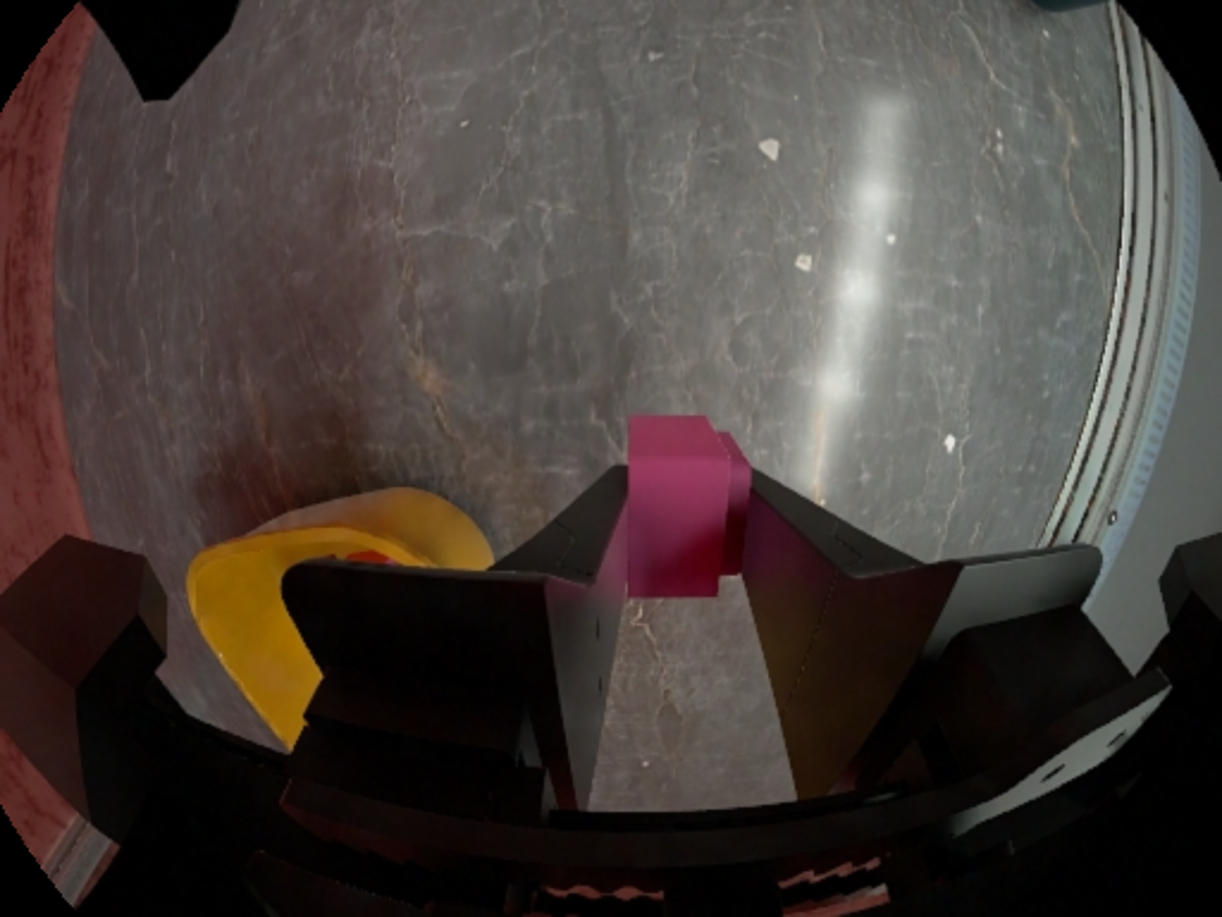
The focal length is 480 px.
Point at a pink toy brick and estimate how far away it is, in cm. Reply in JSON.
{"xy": [681, 464], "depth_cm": 8.9}
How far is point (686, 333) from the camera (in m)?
0.184
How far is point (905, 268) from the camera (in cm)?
17.0
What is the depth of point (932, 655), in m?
0.041
